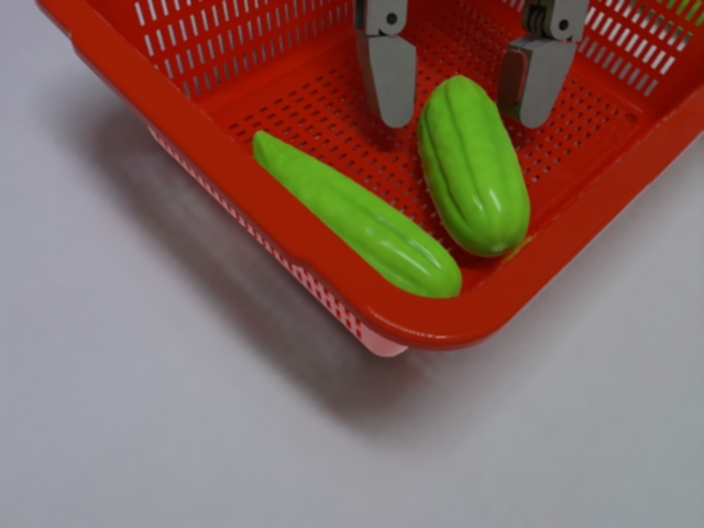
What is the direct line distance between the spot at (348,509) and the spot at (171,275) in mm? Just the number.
145
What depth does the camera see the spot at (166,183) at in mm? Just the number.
347
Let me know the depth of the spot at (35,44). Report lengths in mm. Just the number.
395
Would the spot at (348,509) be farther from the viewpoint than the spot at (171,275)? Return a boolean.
false
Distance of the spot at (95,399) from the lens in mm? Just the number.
276
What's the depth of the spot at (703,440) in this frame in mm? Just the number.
302
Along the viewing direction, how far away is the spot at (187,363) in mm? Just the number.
291
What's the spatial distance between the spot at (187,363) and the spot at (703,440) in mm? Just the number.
254
